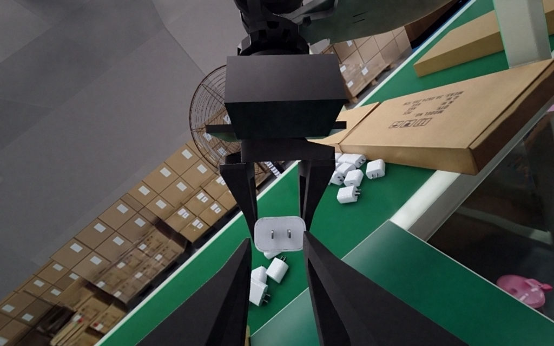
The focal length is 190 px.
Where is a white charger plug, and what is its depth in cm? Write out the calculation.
Location: (274, 236)
Endpoints: (279, 216), (280, 251)
Apparent size = √((280 − 279)² + (251 − 216)²) = 35 px
True size ≈ 2.7 cm
Distance from the camera = focal length × true size / apparent size = 190 × 2.7 / 35 = 14.7 cm
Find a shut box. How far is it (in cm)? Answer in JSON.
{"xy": [475, 38], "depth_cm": 60.1}
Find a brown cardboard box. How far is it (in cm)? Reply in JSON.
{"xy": [433, 140], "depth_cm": 37.1}
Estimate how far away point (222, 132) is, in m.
0.134
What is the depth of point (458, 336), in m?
0.166
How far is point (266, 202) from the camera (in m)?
0.837
